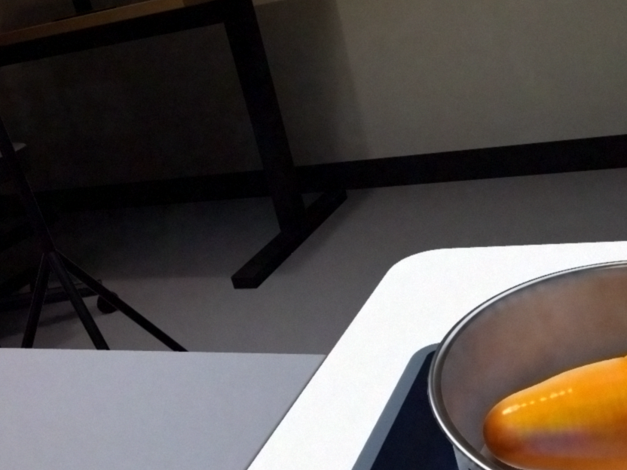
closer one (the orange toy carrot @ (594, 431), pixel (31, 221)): The orange toy carrot @ (594, 431).
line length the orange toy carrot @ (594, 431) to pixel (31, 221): 960 millimeters.
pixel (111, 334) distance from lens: 1789 millimeters.
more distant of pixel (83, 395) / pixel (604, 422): Pixel (83, 395).
